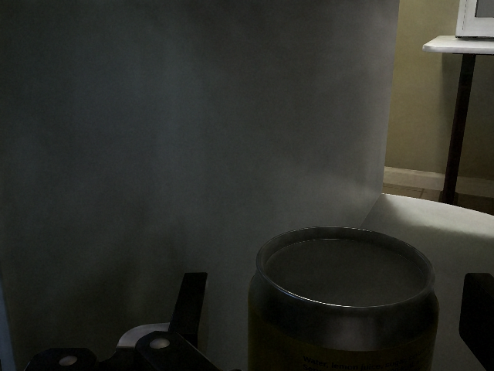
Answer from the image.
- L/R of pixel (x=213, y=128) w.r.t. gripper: left
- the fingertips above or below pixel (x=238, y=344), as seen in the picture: above
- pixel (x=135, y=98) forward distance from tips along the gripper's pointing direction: 0.010 m
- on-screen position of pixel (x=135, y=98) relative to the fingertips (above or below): above
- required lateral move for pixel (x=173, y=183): left
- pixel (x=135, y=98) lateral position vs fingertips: left by 0.062 m
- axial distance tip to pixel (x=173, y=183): 0.031 m
